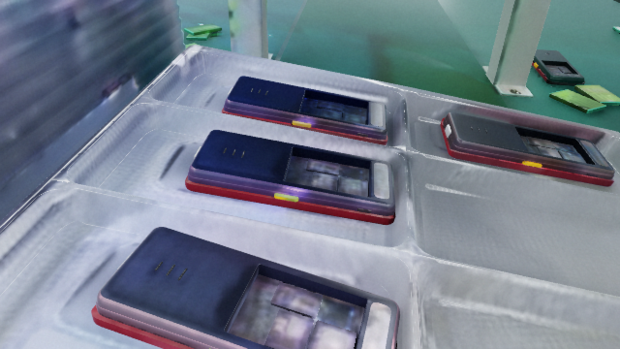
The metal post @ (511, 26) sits 557 mm from the camera.
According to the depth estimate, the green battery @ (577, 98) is 557 mm from the camera.
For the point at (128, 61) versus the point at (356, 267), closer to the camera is the point at (356, 267).
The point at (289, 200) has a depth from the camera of 241 mm.
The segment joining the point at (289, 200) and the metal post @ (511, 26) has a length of 459 mm.
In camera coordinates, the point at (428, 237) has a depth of 242 mm.
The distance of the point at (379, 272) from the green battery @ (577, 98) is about 486 mm.
